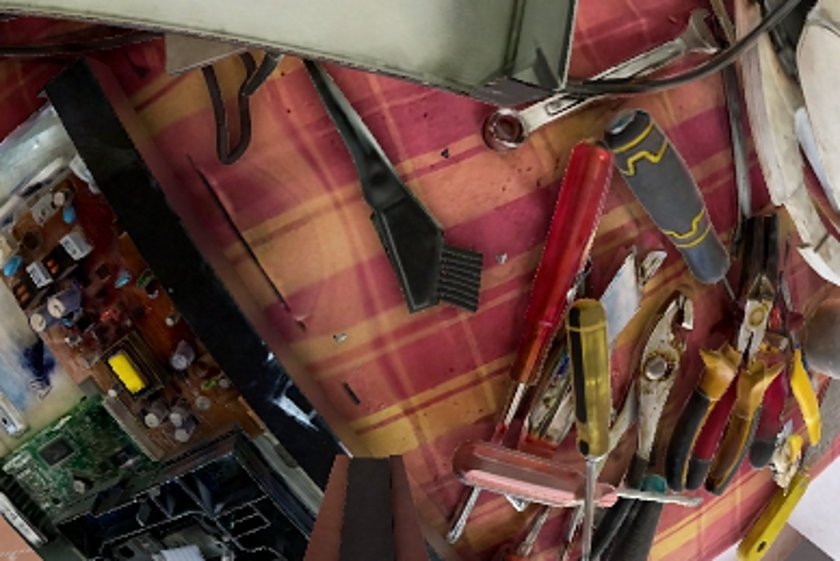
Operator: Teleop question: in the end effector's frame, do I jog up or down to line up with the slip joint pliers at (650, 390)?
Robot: down
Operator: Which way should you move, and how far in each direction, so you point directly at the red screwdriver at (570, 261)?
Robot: right by 9.9 centimetres, up by 6.8 centimetres
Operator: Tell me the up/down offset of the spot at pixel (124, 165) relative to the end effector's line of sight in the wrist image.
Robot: up by 11.3 centimetres
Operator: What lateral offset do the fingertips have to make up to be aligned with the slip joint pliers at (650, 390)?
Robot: right by 16.9 centimetres
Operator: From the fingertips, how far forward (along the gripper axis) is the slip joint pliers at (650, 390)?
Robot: approximately 11.3 centimetres
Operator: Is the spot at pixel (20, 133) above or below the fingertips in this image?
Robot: above
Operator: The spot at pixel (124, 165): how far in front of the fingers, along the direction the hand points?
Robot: approximately 5.0 centimetres
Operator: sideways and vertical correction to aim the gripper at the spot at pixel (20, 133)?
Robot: left by 17.8 centimetres, up by 13.3 centimetres
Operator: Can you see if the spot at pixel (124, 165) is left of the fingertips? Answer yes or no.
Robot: yes
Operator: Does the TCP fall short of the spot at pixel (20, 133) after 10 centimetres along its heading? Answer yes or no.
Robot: no
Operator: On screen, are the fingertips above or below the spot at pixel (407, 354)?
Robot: below
